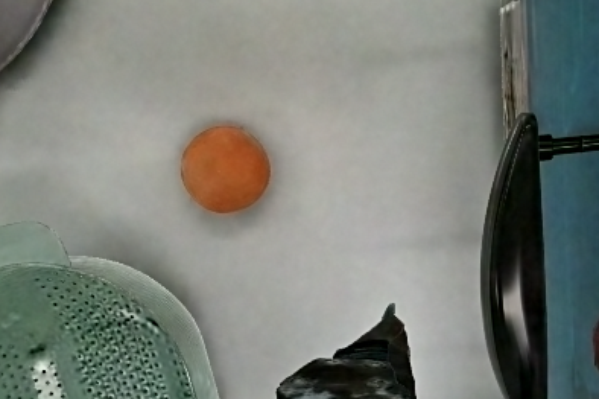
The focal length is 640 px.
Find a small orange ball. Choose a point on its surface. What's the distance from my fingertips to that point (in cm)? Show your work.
Where the fingertips would meet: at (495, 331), depth ~ 19.6 cm
Small orange ball: at (209, 160), depth ~ 41.4 cm
Forward = object depth - fingertip depth = 41.4 - 19.6 = 21.8 cm
Right of the fingertips ~ -13.8 cm
Down from the fingertips ~ -9.0 cm
Total distance = sqrt(forward**2 + right**2 + down**2) = sqrt(21.8**2 + (-13.8)**2 + (-9.0)**2) = 27.3 cm
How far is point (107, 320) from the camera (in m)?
0.475
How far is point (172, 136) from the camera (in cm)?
45.0
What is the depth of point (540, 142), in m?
0.258
